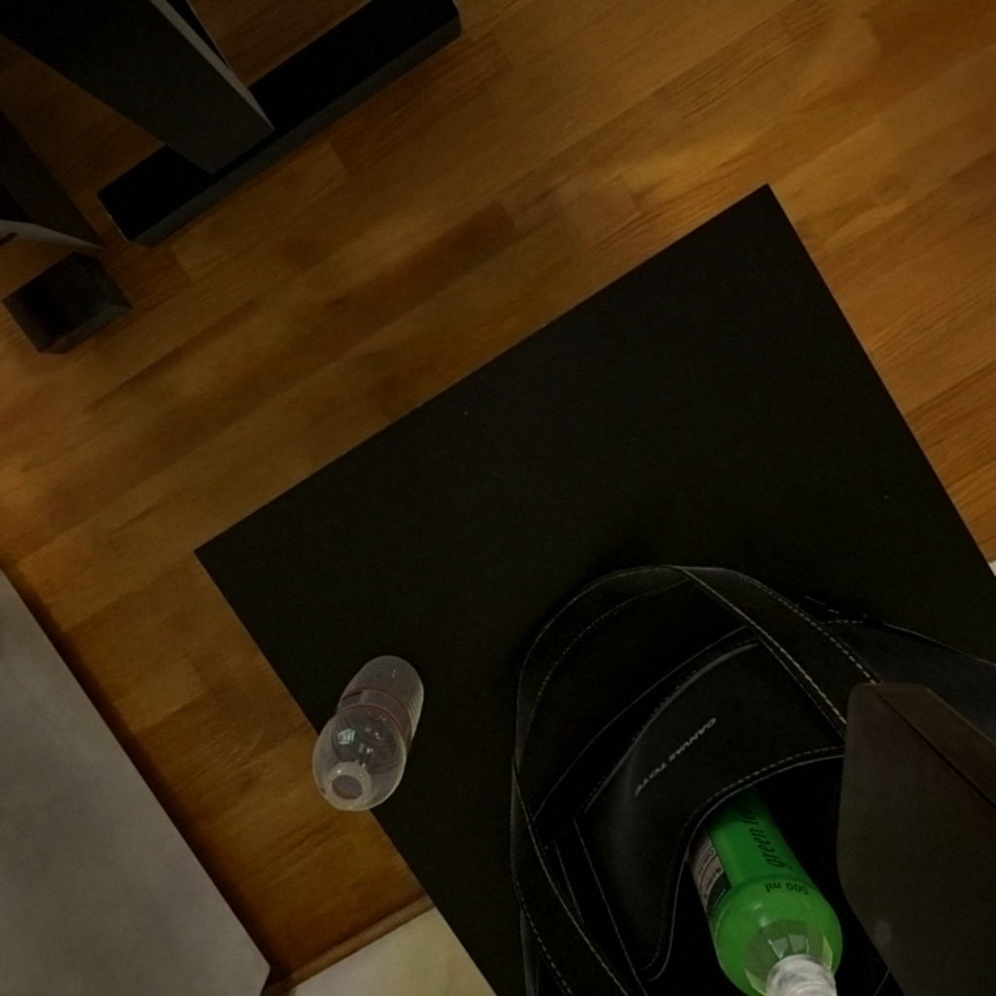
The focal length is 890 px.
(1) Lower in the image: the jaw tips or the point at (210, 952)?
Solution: The point at (210, 952).
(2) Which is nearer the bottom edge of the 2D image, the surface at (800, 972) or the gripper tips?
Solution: The surface at (800, 972).
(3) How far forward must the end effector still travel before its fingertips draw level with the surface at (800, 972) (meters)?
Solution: Approximately 0.278 m.
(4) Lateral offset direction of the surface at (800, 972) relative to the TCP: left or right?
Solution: Right.
